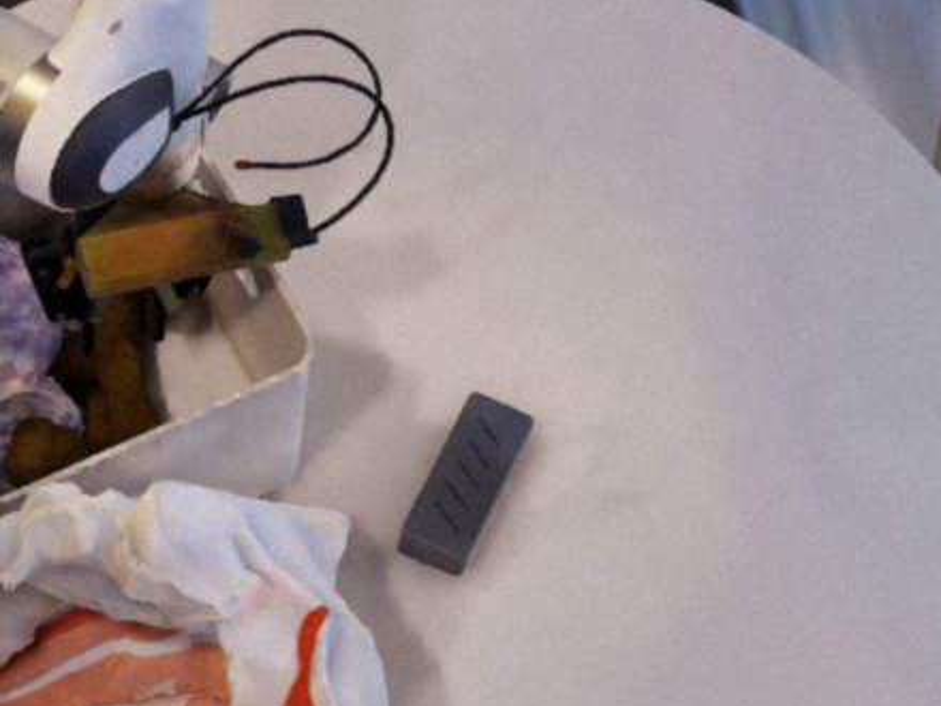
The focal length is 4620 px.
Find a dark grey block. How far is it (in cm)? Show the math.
Pixel: (482, 467)
Edge pixels: (425, 564), (505, 404)
Span in the image = √((505 − 425)² + (564 − 404)²) = 179 px
Physical span ≈ 12.8 cm
Depth = focal length × physical span / span in the image = 4620 × 12.8 / 179 = 330.4 cm
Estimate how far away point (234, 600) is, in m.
2.924
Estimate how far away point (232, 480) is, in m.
3.136
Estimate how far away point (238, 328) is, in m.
3.209
